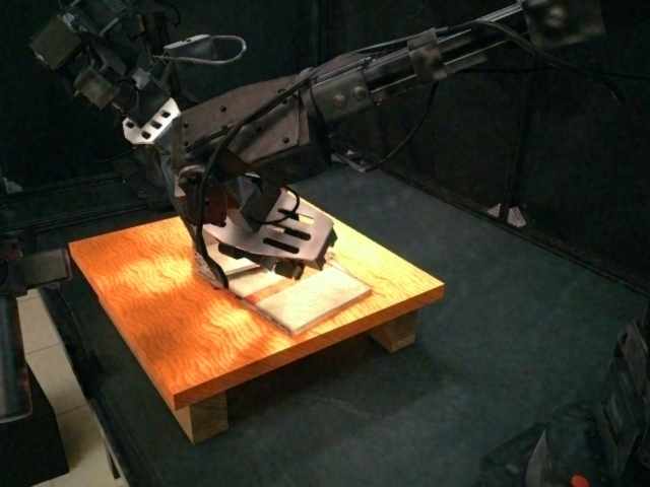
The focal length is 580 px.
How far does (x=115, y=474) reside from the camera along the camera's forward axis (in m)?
1.470

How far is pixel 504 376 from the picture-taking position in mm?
702

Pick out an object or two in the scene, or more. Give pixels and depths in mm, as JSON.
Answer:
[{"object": "wooden platform", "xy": [141, 270], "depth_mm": 729}]

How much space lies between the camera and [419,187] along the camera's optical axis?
1.227 m

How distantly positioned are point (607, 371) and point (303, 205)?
0.956 ft

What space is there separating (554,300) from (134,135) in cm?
61.8

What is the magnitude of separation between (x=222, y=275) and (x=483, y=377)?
41.7 centimetres

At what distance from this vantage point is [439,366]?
717 mm

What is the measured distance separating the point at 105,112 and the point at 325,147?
0.964 meters

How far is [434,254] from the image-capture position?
97.6 cm

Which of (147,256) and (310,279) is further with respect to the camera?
(147,256)

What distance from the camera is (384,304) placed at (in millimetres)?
669

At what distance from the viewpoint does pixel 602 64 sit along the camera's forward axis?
0.876 m

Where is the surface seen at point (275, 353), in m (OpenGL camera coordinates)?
(-0.050, -0.111, -0.588)

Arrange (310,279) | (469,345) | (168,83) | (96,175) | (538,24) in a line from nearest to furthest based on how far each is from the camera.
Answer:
(538,24), (310,279), (469,345), (168,83), (96,175)

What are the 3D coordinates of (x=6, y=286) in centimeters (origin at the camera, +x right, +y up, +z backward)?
(-24.4, -3.3, -44.9)

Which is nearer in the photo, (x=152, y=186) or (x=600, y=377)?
(x=600, y=377)

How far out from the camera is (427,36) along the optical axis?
34.7 centimetres
